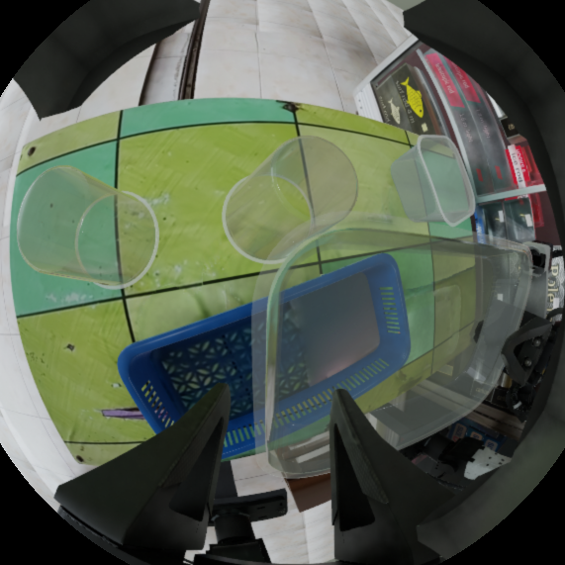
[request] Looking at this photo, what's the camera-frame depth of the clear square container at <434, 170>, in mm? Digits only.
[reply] 316
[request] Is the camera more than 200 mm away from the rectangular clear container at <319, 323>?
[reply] No.
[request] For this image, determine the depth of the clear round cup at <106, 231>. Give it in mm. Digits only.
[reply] 118
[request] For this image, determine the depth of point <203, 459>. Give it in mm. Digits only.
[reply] 68
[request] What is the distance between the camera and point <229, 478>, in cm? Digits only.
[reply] 32.4
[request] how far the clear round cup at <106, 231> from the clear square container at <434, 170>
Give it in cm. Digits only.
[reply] 47.2
